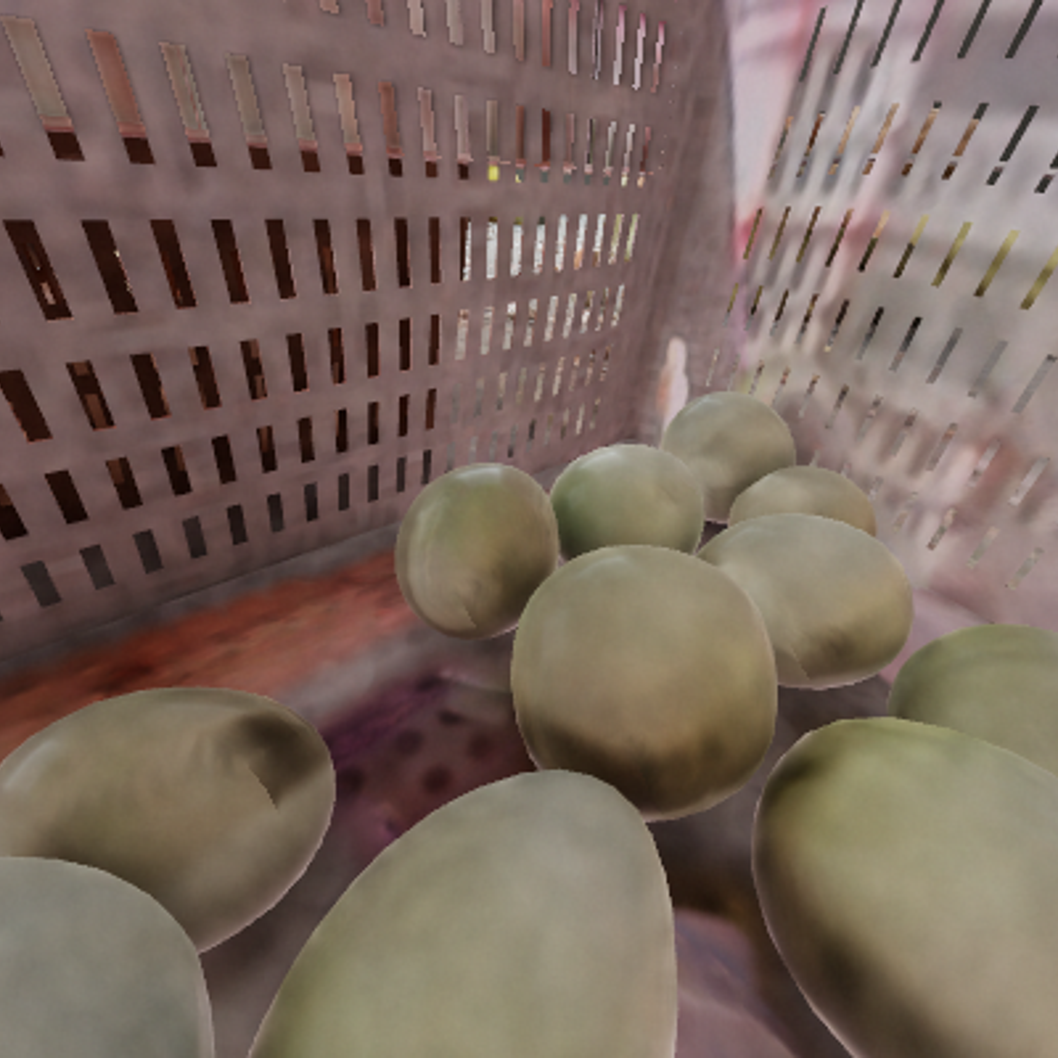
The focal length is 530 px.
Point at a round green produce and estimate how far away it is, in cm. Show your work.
Pixel: (456, 540)
Opposite edges: (424, 624), (526, 473)
Span in pixels = √((526 - 424)² + (624 - 473)²) = 182 px
True span ≈ 7.2 cm
Distance = focal length · true span / span in pixels = 530 · 7.2 / 182 = 21.0 cm
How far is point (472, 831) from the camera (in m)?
0.111
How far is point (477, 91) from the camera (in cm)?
21.7
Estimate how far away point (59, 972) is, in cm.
6.5
